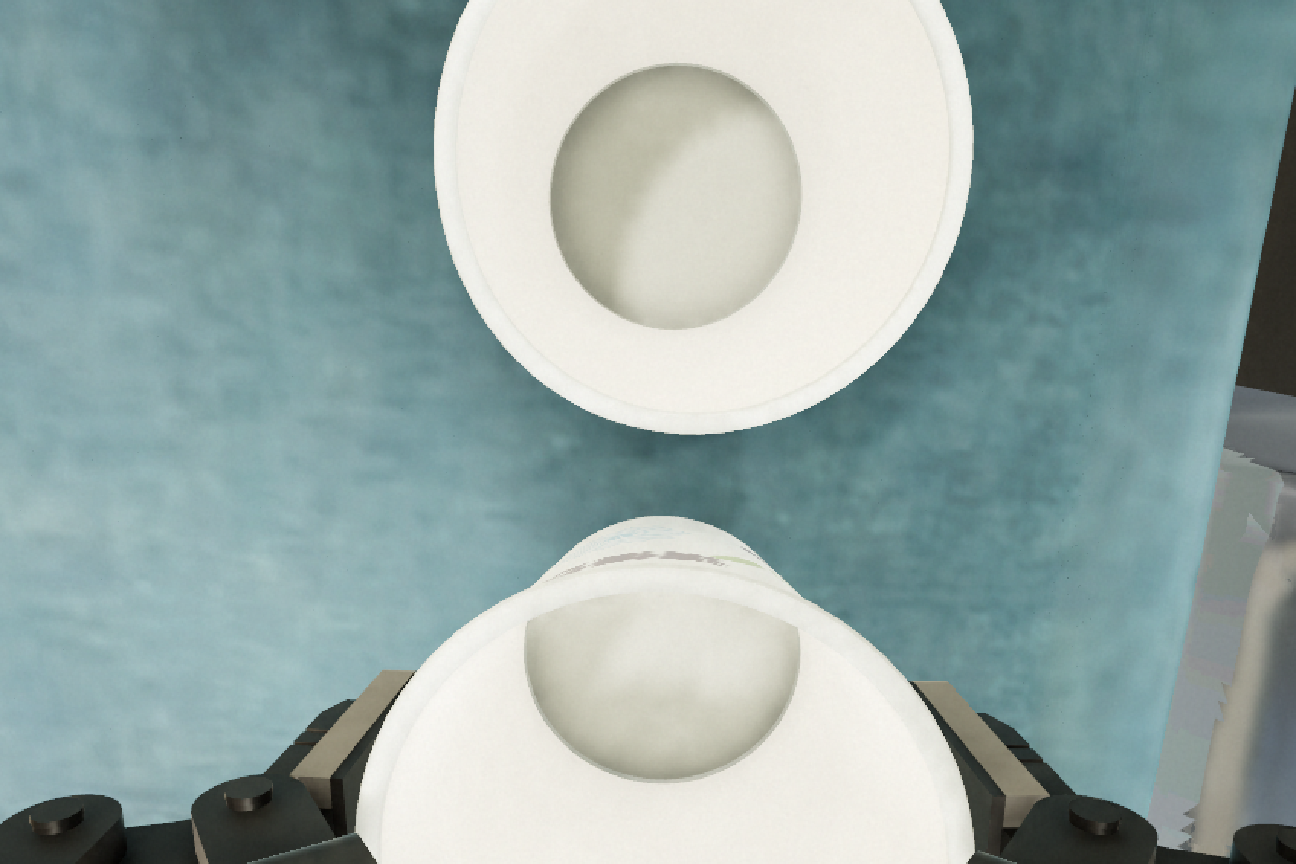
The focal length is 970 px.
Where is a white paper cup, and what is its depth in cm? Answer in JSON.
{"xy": [641, 193], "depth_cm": 20.5}
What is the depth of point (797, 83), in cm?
17.9
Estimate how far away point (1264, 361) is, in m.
0.30
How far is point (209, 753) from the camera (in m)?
0.25
